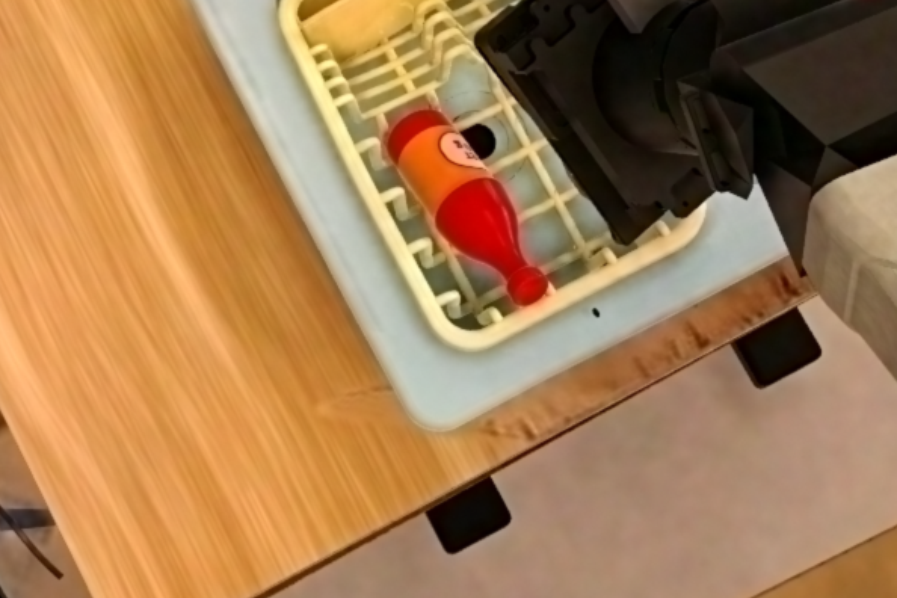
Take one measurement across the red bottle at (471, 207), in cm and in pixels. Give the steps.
Real span ≈ 3.5 cm
Edge pixels: (437, 230), (504, 187)
Span in pixels = sqrt((504 - 437)^2 + (230 - 187)^2) = 80 px
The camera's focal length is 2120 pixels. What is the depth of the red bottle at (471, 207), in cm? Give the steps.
Depth = focal length * real span / span in pixels = 2120 * 3.5 / 80 = 92.8 cm
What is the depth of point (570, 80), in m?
0.773
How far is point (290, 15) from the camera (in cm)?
93.4
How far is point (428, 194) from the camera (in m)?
0.926
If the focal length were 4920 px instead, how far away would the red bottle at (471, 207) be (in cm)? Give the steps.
Depth = focal length * real span / span in pixels = 4920 * 3.5 / 80 = 215.2 cm
